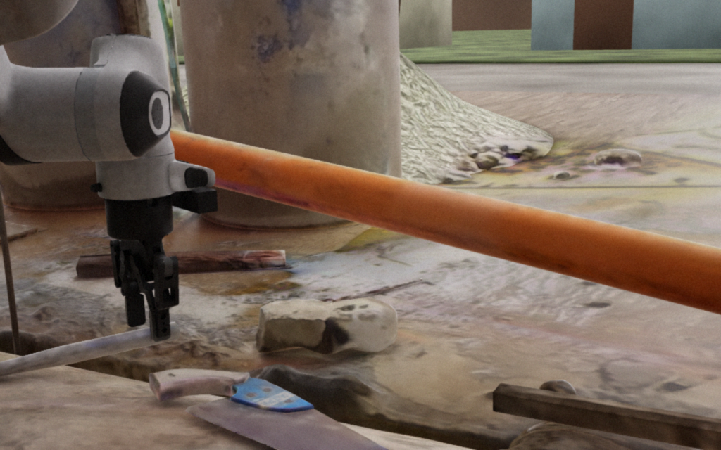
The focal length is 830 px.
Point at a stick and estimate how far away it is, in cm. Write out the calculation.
Position in the image: (674, 426)
Endpoints: (605, 431), (610, 400)
Size in the image = sqrt((610 - 605)**2 + (431 - 400)**2) = 31 px
Physical size ~ 3.9 cm
Depth = focal length * physical size / size in the image = 830 * 3.9 / 31 = 104.4 cm
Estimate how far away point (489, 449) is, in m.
1.089
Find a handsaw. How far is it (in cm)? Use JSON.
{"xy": [271, 420], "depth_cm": 75.7}
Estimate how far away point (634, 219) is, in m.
2.119
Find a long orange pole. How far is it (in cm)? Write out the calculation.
Position in the image: (301, 181)
Endpoints: (440, 243), (453, 189)
Size in the image = sqrt((453 - 440)**2 + (243 - 189)**2) = 56 px
Physical size ~ 8.1 cm
Depth = focal length * physical size / size in the image = 830 * 8.1 / 56 = 120.1 cm
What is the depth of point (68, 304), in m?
1.624
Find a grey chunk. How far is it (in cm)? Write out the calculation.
Position in the image: (324, 321)
Endpoints: (257, 327), (397, 325)
Size in the image = sqrt((397 - 257)**2 + (327 - 325)**2) = 140 px
Physical size ~ 23.7 cm
Depth = focal length * physical size / size in the image = 830 * 23.7 / 140 = 140.5 cm
